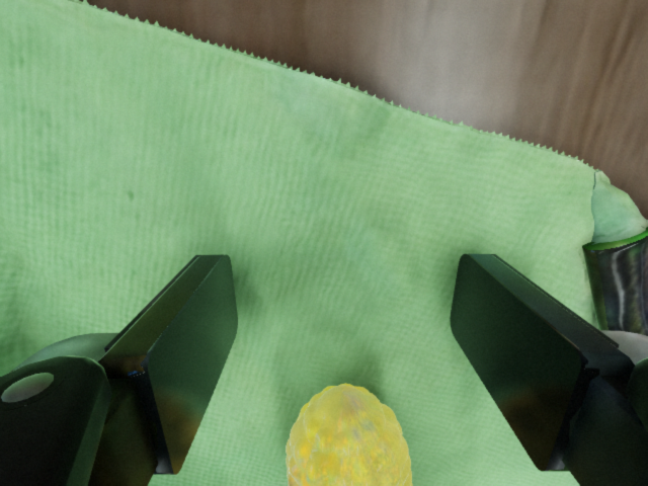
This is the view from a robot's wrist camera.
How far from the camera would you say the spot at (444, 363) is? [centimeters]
around 9.0 centimeters
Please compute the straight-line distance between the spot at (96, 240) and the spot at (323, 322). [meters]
around 0.061 meters
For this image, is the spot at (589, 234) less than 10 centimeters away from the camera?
yes
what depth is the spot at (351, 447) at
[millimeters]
around 67 millimeters
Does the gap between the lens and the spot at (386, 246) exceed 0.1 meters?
no
